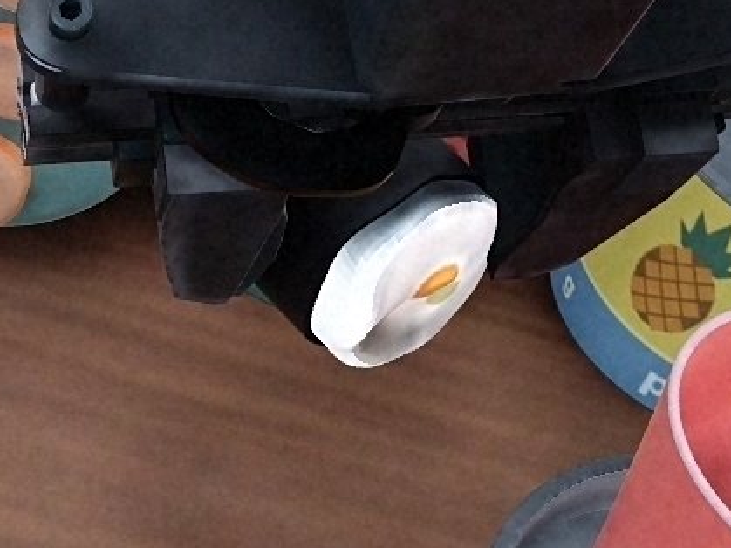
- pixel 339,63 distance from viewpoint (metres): 0.22
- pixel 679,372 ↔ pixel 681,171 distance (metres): 0.03
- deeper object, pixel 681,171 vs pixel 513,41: pixel 681,171
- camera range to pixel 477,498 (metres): 0.34
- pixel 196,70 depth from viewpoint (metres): 0.22
